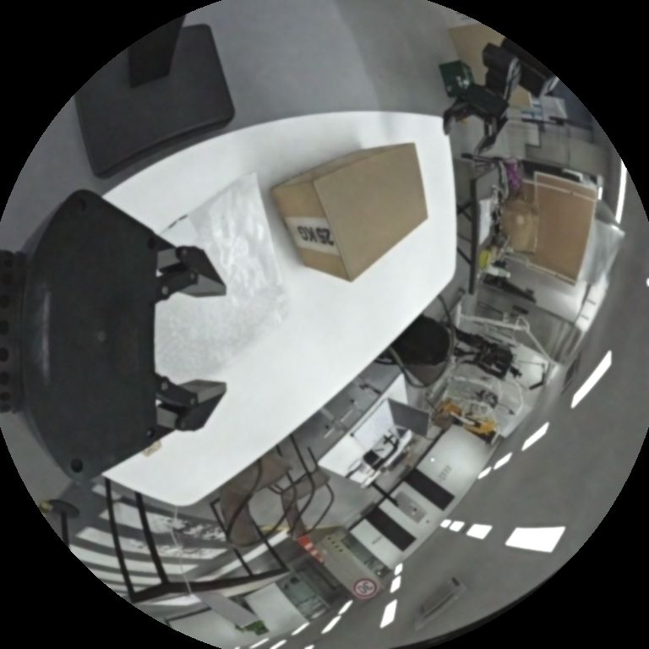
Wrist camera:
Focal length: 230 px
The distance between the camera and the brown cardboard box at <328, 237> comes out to 266 millimetres.
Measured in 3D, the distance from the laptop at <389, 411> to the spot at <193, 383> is 1183 millimetres.
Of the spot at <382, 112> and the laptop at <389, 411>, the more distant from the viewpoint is the laptop at <389, 411>.
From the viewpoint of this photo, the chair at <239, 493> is 1138 millimetres away.
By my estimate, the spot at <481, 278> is 1276 millimetres from the camera.
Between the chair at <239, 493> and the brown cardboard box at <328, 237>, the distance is 1547 millimetres.
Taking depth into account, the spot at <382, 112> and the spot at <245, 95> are 899 millimetres apart.
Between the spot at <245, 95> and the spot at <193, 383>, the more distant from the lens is the spot at <245, 95>.
